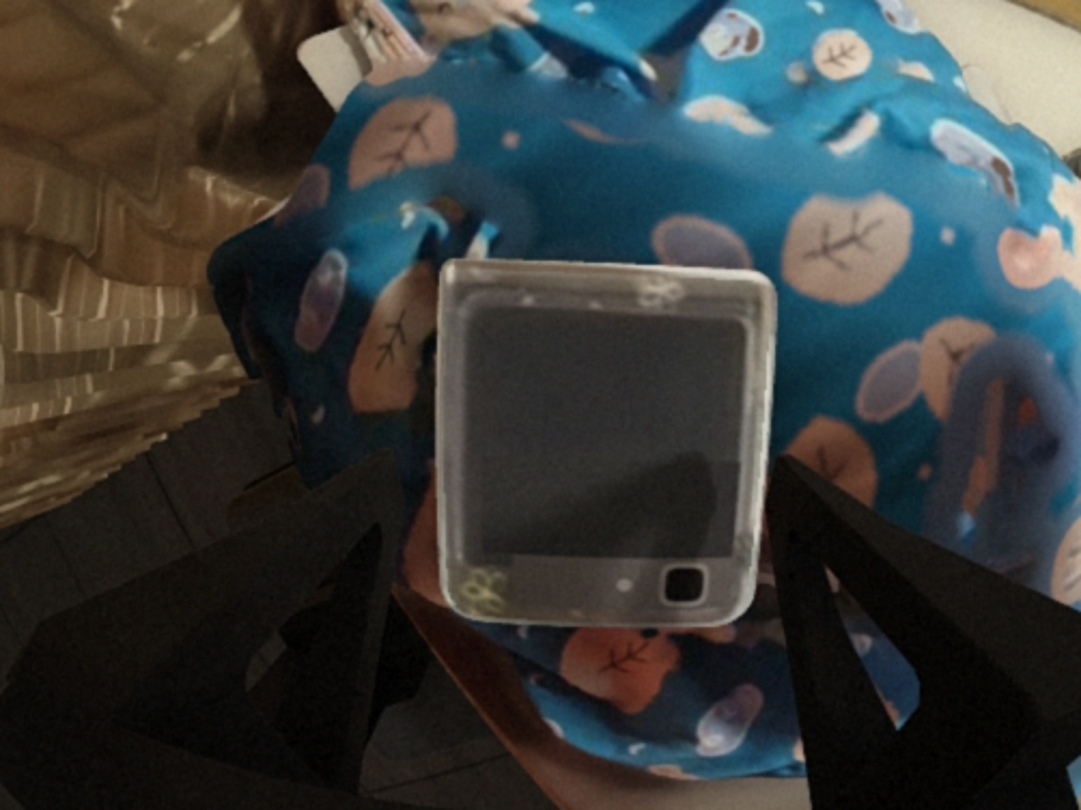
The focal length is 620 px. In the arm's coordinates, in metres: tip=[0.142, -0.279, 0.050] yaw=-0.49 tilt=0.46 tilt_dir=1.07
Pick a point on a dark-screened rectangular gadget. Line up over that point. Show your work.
Dark-screened rectangular gadget: pixel (537, 431)
Going straight down, the gripper lands at: (584, 458)
Error right in the image ~ -0.010 m
Error up in the image ~ 0.006 m
Image right, in the arm's axes = (cos(yaw), sin(yaw)) = (cos(-0.49), sin(-0.49)) = (0.882, -0.471)
Image up, in the arm's axes = (-sin(yaw), cos(yaw)) = (0.471, 0.882)
Move = error right * image right + error up * image up = -0.010 * (0.882, -0.471) + 0.006 * (0.471, 0.882) = (-0.006, 0.010) m
New position = tip + move = (0.142, -0.279) + (-0.006, 0.010) = (0.136, -0.269) m
Length of the move = sqrt((-0.006)**2 + 0.010**2) = 0.012 m
Lined up before the move (within 0.02 m)? 0.012 < 0.02, so yes
